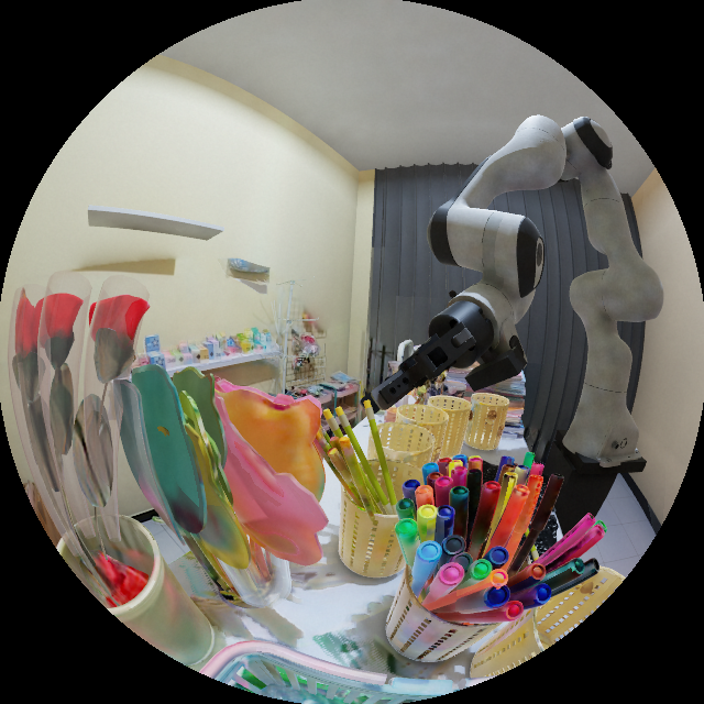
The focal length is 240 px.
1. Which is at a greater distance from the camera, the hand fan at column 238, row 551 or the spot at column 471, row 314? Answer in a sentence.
Of the hand fan at column 238, row 551 and the spot at column 471, row 314, the one farther from the camera is the spot at column 471, row 314.
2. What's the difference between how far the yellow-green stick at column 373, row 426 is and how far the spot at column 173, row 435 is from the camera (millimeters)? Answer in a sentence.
The distance from the camera to the yellow-green stick at column 373, row 426 minus the distance to the spot at column 173, row 435 comes out to 149 millimeters.
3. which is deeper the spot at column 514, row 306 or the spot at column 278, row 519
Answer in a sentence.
From the camera's viewpoint, the farther of the spot at column 514, row 306 and the spot at column 278, row 519 is the spot at column 514, row 306.
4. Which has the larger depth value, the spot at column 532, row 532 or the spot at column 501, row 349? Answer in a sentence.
Of the spot at column 532, row 532 and the spot at column 501, row 349, the more distant from the viewpoint is the spot at column 501, row 349.
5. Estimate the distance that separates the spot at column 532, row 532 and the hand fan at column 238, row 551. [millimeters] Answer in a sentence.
A string stretched from the spot at column 532, row 532 to the hand fan at column 238, row 551 would measure 166 millimeters.
